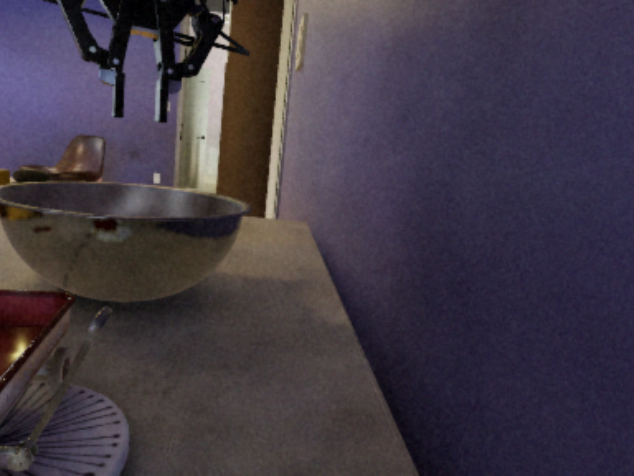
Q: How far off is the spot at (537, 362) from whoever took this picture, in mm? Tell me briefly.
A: The spot at (537, 362) sits about 158 millimeters away.
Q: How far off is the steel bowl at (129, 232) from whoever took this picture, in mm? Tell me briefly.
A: The steel bowl at (129, 232) sits about 289 millimeters away.
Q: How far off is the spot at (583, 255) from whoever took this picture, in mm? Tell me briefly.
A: The spot at (583, 255) sits about 141 millimeters away.
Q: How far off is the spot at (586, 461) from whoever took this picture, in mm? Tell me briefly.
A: The spot at (586, 461) sits about 133 millimeters away.
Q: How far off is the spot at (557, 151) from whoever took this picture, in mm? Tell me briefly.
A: The spot at (557, 151) sits about 157 millimeters away.
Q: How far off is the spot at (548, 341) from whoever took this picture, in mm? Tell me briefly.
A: The spot at (548, 341) sits about 153 millimeters away.
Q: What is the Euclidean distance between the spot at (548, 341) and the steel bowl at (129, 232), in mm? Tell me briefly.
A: approx 242 millimeters
